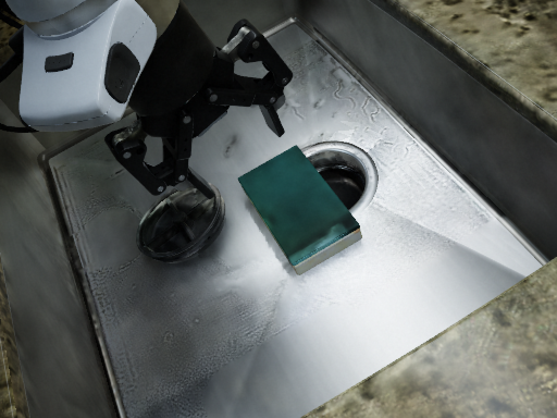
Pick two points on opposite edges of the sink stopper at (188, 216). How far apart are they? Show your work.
Real size ~ 9.8 cm
Edge pixels: (149, 256), (217, 188)
Apparent size = sqrt((217 - 149)**2 + (256 - 188)**2) = 96 px
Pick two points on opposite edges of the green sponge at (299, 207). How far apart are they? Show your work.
Real size ~ 7.3 cm
Edge pixels: (267, 228), (331, 188)
Apparent size = sqrt((331 - 267)**2 + (228 - 188)**2) = 75 px
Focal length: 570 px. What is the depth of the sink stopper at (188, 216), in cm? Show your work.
Distance = focal length * real size / apparent size = 570 * 9.8 / 96 = 58.2 cm
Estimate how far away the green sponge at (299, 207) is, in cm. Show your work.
Distance = focal length * real size / apparent size = 570 * 7.3 / 75 = 55.5 cm
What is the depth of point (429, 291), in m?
0.49
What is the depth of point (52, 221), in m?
0.64
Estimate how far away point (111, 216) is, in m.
0.65
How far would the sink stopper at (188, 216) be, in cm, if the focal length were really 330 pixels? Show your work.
Distance = focal length * real size / apparent size = 330 * 9.8 / 96 = 33.7 cm
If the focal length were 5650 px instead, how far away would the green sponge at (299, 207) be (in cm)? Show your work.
Distance = focal length * real size / apparent size = 5650 * 7.3 / 75 = 549.9 cm
